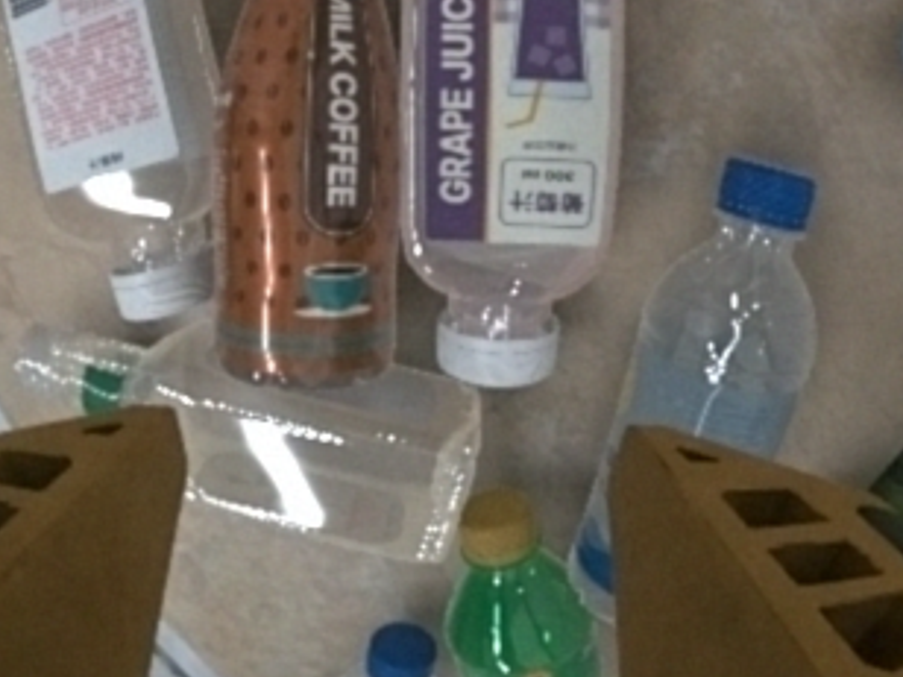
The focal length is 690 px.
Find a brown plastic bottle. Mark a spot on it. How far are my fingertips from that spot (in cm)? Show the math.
Where the fingertips would meet: at (398, 446), depth: about 9.6 cm
Brown plastic bottle: at (285, 218), depth: about 18.3 cm
Forward = object depth - fingertip depth = 18.3 - 9.6 = 8.7 cm
Right of the fingertips: about -3.1 cm
Down from the fingertips: about -4.0 cm
Total distance = sqrt(forward^2 + right^2 + down^2) = sqrt(8.7^2 + (-3.1)^2 + (-4.0)^2) = 10.1 cm
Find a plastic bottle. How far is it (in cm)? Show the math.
Location: (523, 241)
Edges: (399, 121), (621, 125)
Apparent size = sqrt((621 - 399)^2 + (125 - 121)^2) = 222 px
True size: about 6.4 cm
Depth = focal length * true size / apparent size = 690 * 6.4 / 222 = 19.9 cm
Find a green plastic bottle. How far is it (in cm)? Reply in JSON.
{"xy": [526, 608], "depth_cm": 23.0}
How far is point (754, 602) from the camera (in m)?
0.050
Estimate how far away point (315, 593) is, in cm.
29.8
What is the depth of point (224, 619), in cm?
31.0
